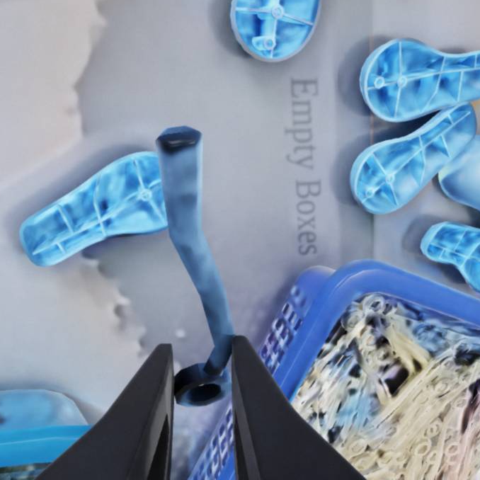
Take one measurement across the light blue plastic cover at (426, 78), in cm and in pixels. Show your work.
True size ≈ 3.1 cm
Endpoints: (421, 116), (432, 47)
Apparent size = √((432 - 421)² + (116 - 47)²) = 70 px
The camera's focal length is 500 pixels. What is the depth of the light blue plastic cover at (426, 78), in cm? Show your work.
Depth = focal length × true size / apparent size = 500 × 3.1 / 70 = 22.1 cm
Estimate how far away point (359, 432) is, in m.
0.30
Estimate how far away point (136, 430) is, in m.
0.07
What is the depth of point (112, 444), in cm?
7.0
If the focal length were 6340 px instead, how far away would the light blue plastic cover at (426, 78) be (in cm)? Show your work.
Depth = focal length × true size / apparent size = 6340 × 3.1 / 70 = 280.8 cm
